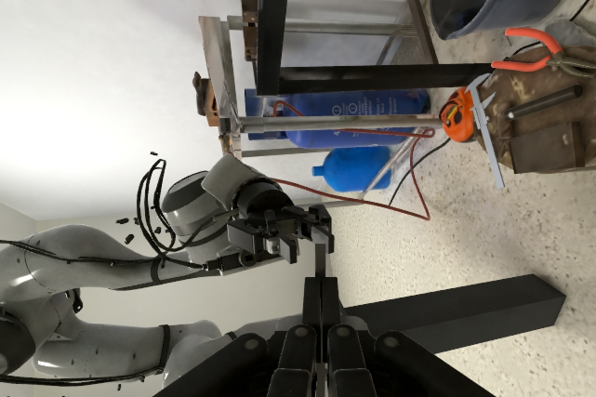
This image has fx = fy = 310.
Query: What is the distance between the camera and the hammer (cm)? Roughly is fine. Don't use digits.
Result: Forty-seven centimetres
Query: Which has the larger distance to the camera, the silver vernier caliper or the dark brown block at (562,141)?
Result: The silver vernier caliper
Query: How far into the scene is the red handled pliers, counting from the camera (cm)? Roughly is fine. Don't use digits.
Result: Forty-five centimetres
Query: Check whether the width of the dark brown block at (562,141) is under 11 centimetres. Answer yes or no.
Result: Yes
